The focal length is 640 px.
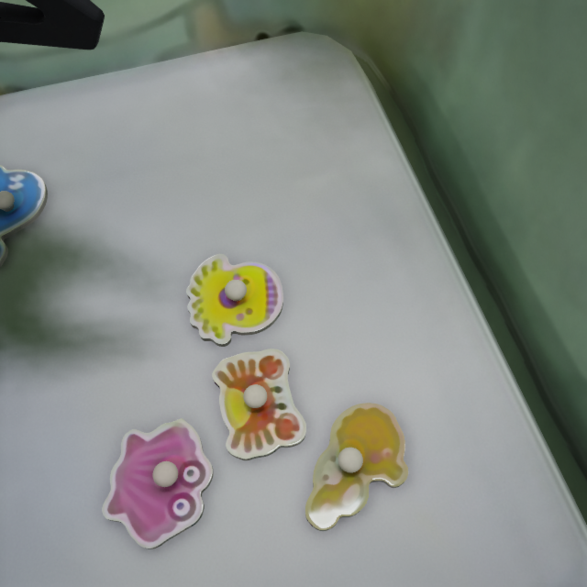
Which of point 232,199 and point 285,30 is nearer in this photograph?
point 232,199

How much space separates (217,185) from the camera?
421 mm

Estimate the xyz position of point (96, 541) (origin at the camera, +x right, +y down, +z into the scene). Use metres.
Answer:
(-0.099, 0.124, 0.321)

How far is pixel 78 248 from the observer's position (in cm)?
40.0

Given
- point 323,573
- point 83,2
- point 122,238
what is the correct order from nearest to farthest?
point 83,2, point 323,573, point 122,238

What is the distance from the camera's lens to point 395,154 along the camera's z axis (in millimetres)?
431

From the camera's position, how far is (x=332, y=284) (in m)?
0.387

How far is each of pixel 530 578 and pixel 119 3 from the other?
41.9cm

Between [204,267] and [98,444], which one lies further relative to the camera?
[204,267]

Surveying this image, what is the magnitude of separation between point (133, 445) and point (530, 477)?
8.21 inches

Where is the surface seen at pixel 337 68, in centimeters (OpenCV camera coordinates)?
(3.2, -16.4, 46.8)

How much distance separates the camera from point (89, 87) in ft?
1.503

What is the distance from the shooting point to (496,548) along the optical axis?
31.8 cm

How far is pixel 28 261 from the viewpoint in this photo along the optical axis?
39.6cm

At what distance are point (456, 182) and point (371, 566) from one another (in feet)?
0.852

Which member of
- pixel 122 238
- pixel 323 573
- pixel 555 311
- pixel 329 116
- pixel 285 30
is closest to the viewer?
pixel 323 573

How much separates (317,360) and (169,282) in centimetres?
10.3

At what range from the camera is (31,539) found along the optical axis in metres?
0.322

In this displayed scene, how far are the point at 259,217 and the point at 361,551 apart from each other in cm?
20.6

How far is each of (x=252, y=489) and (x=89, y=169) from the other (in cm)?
23.8

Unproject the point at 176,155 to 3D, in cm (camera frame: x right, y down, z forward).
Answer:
(-7.9, -9.3, 43.3)

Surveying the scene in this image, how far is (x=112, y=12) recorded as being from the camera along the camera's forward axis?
42.8cm
